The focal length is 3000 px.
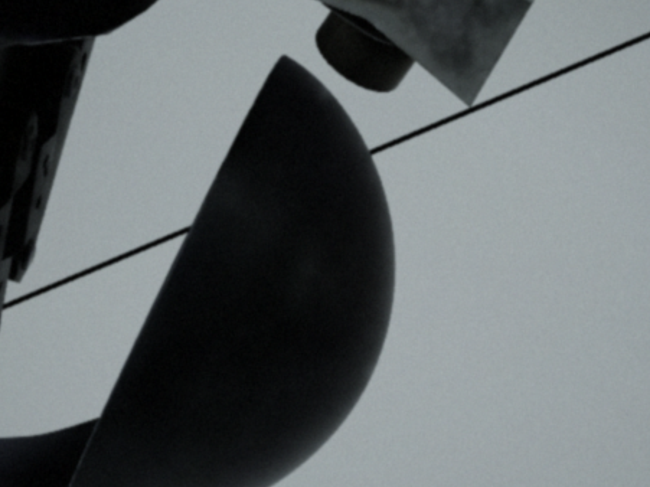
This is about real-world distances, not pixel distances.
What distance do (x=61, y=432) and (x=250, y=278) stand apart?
0.088 metres

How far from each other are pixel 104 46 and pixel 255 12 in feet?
0.227

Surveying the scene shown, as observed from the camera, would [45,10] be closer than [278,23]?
Yes

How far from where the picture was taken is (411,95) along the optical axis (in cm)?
124.5

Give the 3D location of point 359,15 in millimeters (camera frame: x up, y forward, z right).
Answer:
(33, 430, 5)

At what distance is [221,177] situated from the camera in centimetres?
48.6

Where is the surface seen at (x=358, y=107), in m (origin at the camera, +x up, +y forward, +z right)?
(0.056, 1.239, 0.014)

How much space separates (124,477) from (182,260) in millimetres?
39

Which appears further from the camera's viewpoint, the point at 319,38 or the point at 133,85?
the point at 133,85

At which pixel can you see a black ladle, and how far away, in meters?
[274, 251], 0.487 meters

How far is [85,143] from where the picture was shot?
4.016 feet

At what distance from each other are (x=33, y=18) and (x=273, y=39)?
0.813 metres

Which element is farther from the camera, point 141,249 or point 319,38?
point 141,249

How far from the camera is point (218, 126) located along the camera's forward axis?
123.1cm

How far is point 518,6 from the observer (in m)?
0.423

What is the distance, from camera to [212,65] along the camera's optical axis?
49.99 inches

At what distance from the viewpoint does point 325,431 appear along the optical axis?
0.512 m

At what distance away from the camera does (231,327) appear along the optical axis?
0.482 metres
